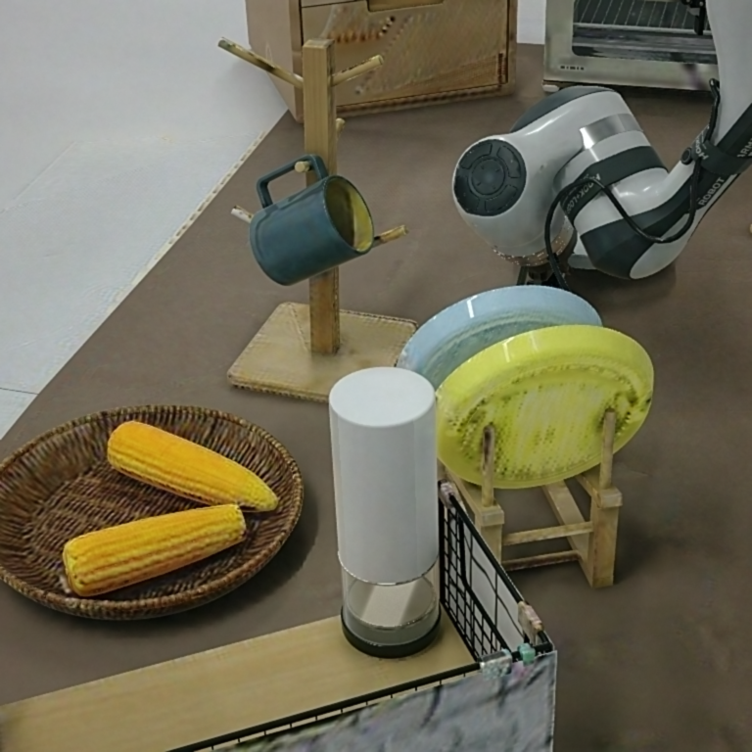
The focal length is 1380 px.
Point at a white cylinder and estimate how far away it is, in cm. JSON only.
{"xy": [403, 465], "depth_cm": 78.0}
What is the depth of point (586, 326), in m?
1.010
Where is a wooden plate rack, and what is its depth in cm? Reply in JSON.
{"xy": [591, 558], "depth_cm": 112.7}
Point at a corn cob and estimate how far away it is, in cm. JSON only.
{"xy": [128, 556], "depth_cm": 111.5}
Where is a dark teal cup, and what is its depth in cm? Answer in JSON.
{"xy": [309, 236], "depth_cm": 127.2}
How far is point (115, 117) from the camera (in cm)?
202.4
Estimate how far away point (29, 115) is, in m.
2.044
